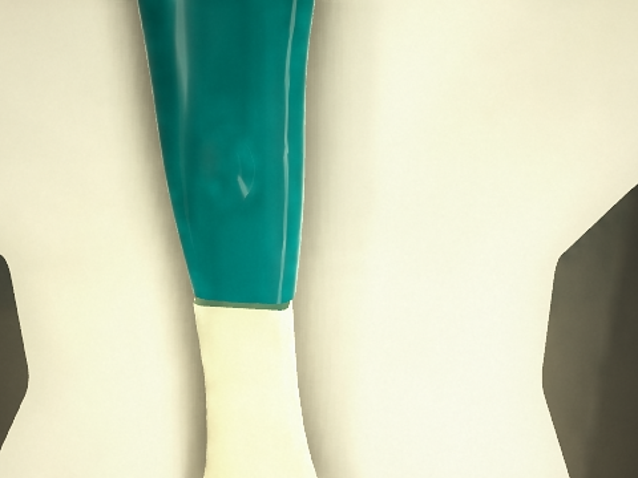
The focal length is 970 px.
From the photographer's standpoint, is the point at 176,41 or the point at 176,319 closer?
the point at 176,41

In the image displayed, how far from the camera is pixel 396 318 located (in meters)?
0.125

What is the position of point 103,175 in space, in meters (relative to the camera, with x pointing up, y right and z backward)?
(0.008, -0.026, -0.115)

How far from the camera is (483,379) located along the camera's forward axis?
129 millimetres

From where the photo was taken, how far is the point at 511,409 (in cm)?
13.2

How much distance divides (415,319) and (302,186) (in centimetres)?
3.0

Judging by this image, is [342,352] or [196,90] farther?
[342,352]

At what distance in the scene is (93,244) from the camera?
120 millimetres

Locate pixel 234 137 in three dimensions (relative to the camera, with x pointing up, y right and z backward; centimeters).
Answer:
(1.1, -0.9, -10.1)

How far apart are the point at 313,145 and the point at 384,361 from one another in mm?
32

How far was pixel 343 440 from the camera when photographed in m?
0.135

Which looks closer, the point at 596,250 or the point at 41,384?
the point at 596,250

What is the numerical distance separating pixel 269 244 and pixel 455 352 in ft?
0.114

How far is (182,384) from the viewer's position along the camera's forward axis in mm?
130

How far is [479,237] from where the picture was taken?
0.119 meters

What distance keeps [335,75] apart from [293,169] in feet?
0.045

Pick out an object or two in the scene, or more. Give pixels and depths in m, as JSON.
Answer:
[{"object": "pasta spoon", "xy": [227, 96], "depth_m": 0.099}]

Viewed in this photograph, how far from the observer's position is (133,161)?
0.114 meters
